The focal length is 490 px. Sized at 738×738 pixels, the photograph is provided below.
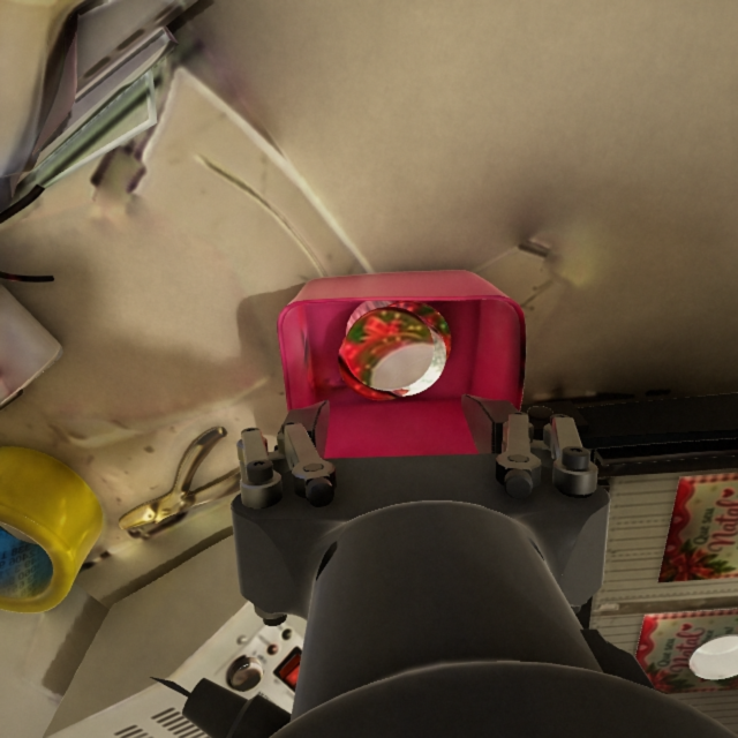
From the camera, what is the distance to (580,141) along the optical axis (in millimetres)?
271

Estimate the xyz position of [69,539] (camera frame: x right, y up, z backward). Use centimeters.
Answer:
(-20.4, -11.6, -33.4)

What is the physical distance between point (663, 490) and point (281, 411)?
261 mm

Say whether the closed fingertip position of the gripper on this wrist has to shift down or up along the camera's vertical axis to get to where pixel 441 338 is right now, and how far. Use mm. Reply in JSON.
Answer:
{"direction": "up", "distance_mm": 34}

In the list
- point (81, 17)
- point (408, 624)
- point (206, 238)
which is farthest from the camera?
point (206, 238)

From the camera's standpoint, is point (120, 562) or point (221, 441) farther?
point (120, 562)

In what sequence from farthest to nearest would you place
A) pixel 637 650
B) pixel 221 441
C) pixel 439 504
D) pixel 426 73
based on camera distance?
pixel 637 650 > pixel 221 441 > pixel 426 73 > pixel 439 504

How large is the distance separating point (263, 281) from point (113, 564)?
277 millimetres

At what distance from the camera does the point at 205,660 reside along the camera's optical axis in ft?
0.972

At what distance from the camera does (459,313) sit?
1.009 ft

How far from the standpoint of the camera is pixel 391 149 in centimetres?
27.2

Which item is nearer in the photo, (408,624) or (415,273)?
(408,624)

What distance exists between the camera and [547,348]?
12.73 inches

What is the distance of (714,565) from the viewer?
1.154ft

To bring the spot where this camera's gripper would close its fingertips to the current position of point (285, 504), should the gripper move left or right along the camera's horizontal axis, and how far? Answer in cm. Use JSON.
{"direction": "left", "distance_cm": 3.3}

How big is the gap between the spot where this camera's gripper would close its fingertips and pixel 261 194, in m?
0.145

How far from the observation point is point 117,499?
374 mm

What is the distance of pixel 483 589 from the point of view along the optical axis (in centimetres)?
6.9

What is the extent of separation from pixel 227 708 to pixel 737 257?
355mm

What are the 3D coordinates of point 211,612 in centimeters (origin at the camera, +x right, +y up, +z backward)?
(-10.1, -15.6, -31.4)

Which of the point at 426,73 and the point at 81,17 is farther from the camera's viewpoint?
the point at 426,73

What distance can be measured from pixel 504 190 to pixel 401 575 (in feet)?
0.845

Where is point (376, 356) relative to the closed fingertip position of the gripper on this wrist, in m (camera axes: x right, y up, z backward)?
(-0.008, 0.023, -0.055)

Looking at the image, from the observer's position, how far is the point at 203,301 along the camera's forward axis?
1.010 ft

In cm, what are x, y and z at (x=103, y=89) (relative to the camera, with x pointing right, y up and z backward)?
(-13.1, 13.7, -24.1)

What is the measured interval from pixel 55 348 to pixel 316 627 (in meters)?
0.299

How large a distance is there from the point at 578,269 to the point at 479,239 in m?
0.065
